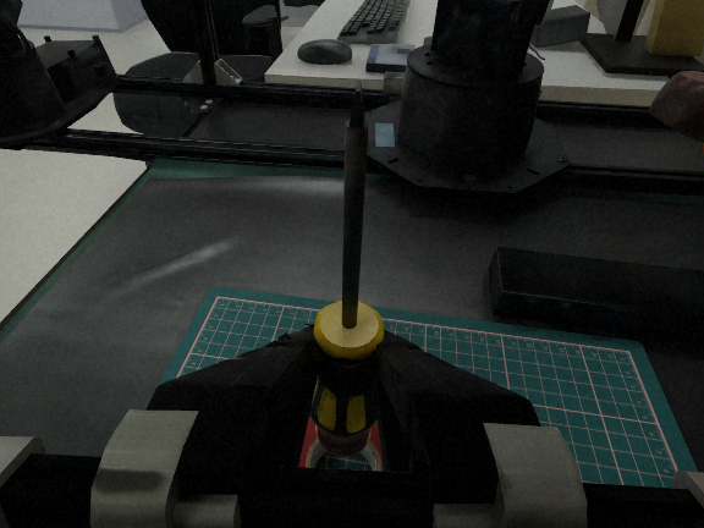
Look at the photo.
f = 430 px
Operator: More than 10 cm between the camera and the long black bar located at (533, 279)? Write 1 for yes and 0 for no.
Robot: 1
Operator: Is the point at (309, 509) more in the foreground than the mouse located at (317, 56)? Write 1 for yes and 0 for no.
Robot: 1
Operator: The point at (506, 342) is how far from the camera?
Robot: The depth of the point at (506, 342) is 28.8 cm.
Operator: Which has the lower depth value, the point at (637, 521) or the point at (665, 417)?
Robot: Between the point at (637, 521) and the point at (665, 417), the one closer to the camera is the point at (637, 521).
